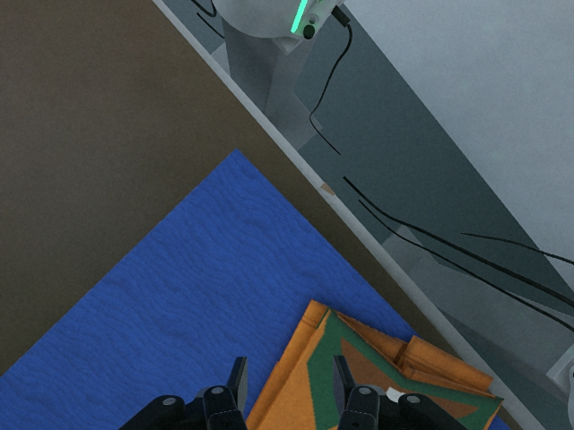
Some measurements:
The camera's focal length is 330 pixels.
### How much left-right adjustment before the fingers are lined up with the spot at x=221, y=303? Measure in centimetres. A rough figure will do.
Roughly 5 centimetres left for the spot at x=221, y=303.

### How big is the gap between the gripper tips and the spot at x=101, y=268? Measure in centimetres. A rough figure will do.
The spot at x=101, y=268 is 25 centimetres away.

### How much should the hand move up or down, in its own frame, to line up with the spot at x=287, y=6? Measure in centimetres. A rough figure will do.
Shift 32 centimetres up.

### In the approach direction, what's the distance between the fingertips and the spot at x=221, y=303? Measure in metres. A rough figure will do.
0.08 metres more.

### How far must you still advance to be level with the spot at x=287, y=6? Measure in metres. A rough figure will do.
Around 0.19 metres forward.

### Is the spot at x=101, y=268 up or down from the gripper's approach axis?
It's up.

